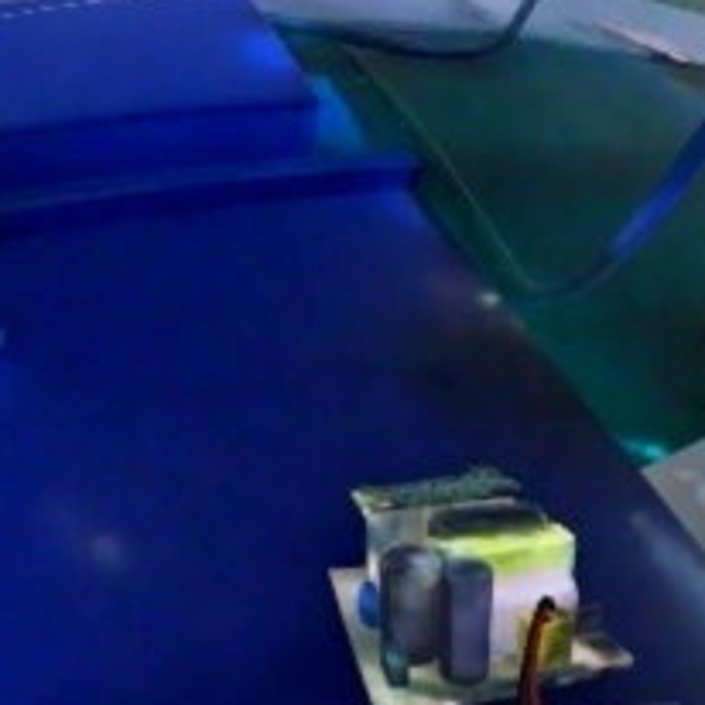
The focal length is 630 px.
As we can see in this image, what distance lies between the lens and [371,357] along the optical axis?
0.177 meters

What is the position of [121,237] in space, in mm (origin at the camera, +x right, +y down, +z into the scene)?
(-78, -36, 200)

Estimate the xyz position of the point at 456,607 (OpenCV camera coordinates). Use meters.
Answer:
(0.013, 0.037, 0.086)

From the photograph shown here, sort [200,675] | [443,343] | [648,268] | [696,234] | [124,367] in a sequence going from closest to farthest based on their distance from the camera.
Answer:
1. [200,675]
2. [124,367]
3. [443,343]
4. [648,268]
5. [696,234]

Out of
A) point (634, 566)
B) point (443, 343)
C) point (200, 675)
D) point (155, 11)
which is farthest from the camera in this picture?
point (155, 11)

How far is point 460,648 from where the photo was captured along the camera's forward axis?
3.42 inches

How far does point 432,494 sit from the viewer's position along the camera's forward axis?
119 mm

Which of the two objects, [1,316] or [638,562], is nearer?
[638,562]

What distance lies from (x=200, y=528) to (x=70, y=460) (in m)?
0.037

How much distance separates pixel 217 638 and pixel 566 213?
213 mm

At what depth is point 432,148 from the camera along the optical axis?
0.256 metres

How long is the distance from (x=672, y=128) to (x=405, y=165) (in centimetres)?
23.6

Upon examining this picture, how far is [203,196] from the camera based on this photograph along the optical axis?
8.35 inches

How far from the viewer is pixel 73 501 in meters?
0.135

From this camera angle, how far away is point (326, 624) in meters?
0.123

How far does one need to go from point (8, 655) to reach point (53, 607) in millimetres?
15

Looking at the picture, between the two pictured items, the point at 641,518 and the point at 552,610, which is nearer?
the point at 552,610

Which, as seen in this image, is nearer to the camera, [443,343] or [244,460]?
[244,460]

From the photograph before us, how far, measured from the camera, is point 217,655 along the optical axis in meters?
0.116

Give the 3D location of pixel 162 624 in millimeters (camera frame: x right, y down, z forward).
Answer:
(-42, 54, 119)

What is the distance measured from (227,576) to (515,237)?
0.539 ft

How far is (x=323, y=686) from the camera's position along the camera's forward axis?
11.3 centimetres

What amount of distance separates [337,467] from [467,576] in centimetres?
6.8
